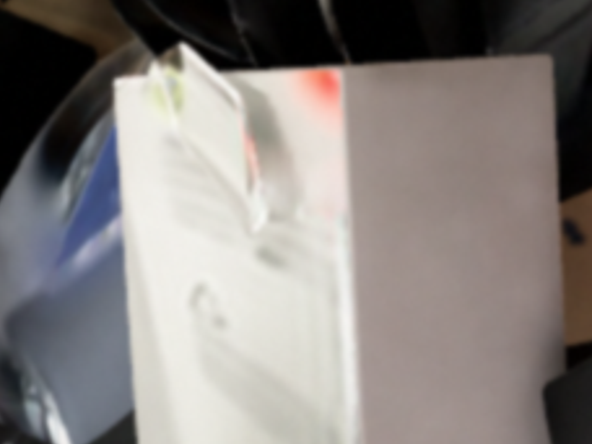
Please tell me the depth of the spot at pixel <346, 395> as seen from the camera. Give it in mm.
78 millimetres

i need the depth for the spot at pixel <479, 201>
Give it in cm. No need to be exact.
9 centimetres

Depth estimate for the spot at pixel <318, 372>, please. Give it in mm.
81 millimetres

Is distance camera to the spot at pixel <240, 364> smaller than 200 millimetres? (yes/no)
yes

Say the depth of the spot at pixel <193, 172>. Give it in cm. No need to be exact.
10 centimetres

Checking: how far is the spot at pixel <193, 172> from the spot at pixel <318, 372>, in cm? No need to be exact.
3 centimetres

